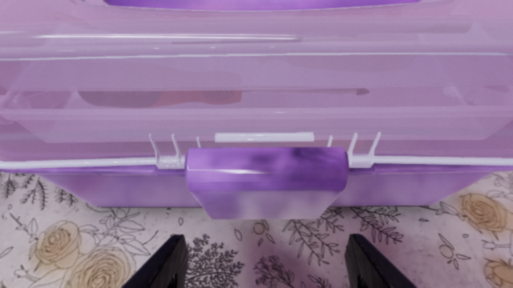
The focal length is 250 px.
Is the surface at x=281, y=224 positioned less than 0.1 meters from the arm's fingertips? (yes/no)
yes
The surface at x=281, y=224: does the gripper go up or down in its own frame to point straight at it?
To aim directly at the surface at x=281, y=224, the end effector must shift, in its own frame, down.
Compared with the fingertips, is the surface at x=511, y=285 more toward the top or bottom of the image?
The surface at x=511, y=285 is closer to the bottom edge than the fingertips.
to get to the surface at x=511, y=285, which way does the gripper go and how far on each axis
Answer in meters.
From the current fingertip position, the surface at x=511, y=285 is reached by moving 0.144 meters to the right, 0.059 meters down and 0.021 meters forward.
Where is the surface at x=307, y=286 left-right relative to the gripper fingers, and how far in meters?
The off-center distance of the surface at x=307, y=286 from the gripper centerline is 0.026 meters to the right.
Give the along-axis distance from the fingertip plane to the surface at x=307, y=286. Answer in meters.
To be level with the surface at x=307, y=286, the gripper must still advance 0.020 meters.
